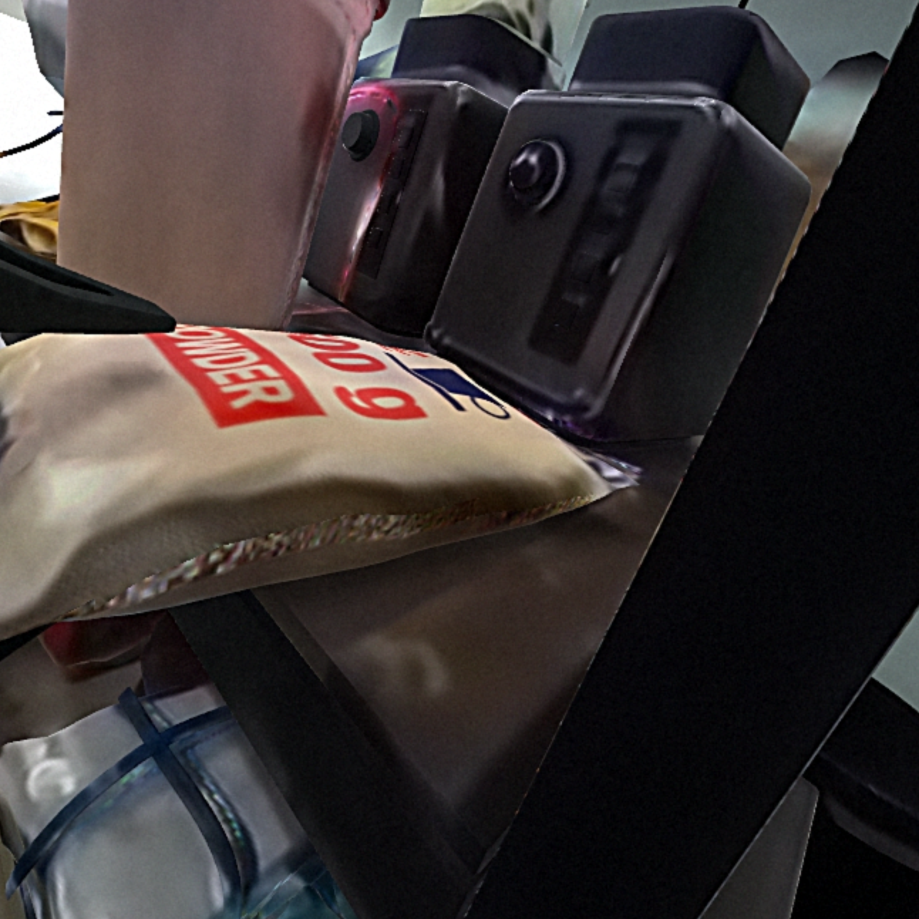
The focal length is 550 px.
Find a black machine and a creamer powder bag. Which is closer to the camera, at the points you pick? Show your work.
Black machine: pixel (632, 197), depth ≈ 31.7 cm
Creamer powder bag: pixel (211, 478), depth ≈ 12.8 cm
Compare the depths: 12.8 < 31.7
Closer to the camera: creamer powder bag
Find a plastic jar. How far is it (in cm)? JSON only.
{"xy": [160, 194], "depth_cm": 27.2}
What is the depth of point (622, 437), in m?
0.348
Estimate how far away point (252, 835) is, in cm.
39.2
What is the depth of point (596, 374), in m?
0.328
